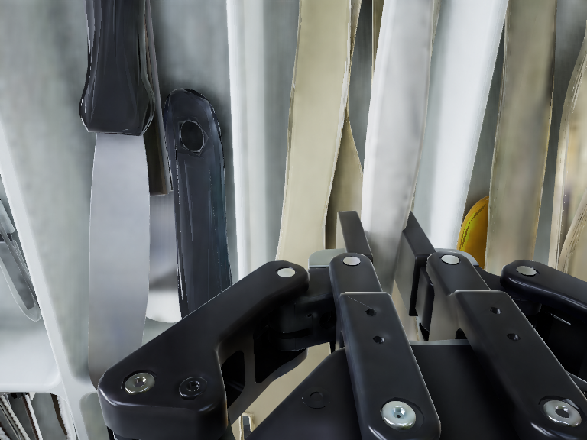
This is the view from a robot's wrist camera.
Q1. quick check: the black handled utensil seen at [120, 88] left or right of the tool tip
A1. From what I can see, left.

Q2. In the picture from the camera on the wrist, what's the up/down difference between the black handled utensil seen at [120, 88] and the gripper's direction line?
A2. Offset is 50 millimeters up.

Q3. In the approach direction, what's the distance between the fingertips and the black handled utensil seen at [120, 88]?
A3. Close to 30 millimeters.

